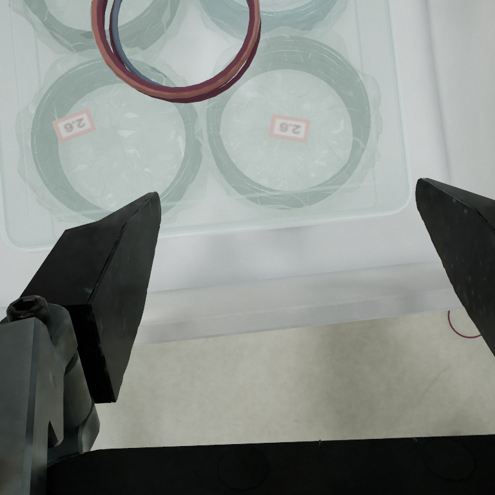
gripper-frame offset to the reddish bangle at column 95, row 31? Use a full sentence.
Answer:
Move the gripper 6.1 cm left, 3.3 cm up and 5.9 cm forward.
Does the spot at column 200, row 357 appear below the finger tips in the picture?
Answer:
Yes.
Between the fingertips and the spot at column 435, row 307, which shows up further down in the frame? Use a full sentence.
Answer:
In the frame, the spot at column 435, row 307 appears further down.
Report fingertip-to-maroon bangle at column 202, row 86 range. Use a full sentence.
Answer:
The maroon bangle at column 202, row 86 lies roughly 5.6 cm from the fingertips.
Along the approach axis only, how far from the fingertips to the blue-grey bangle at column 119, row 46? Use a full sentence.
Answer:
Looking down the gripper's axis, the fingertips are behind the blue-grey bangle at column 119, row 46 by 6.3 cm.
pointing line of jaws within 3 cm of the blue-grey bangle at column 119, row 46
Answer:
no
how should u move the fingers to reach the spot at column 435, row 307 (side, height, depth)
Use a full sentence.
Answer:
I can touch the spot at column 435, row 307 with my fingertips by moving 5.0 cm right, 4.5 cm down and 0.9 cm forward.
